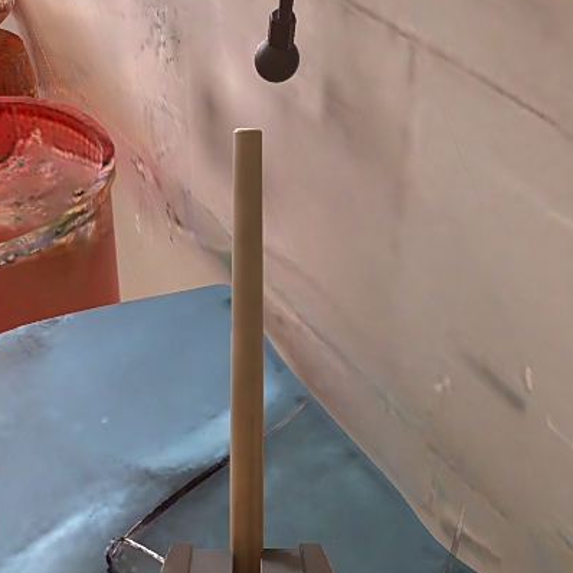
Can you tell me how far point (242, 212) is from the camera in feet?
0.591

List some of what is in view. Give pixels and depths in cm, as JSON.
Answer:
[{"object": "eyeglasses", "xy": [123, 565], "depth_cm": 47.6}]

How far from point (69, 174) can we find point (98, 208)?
0.128 meters

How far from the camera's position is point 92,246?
900 mm

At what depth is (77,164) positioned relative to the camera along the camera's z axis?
98.4cm

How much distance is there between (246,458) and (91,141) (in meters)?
0.789

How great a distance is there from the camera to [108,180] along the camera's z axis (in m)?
0.883

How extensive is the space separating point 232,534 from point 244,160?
2.80 inches

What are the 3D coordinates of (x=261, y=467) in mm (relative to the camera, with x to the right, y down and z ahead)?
(-5, 34, 192)

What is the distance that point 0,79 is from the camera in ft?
3.691

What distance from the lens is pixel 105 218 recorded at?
91.3 centimetres

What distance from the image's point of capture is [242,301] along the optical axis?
0.603 feet

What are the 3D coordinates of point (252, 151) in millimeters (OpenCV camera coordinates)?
(-6, -23, 178)

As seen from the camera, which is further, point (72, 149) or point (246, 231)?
point (72, 149)

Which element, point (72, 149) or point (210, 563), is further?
point (72, 149)

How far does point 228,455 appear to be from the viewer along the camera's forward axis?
54.1 centimetres

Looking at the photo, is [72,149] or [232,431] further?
[72,149]
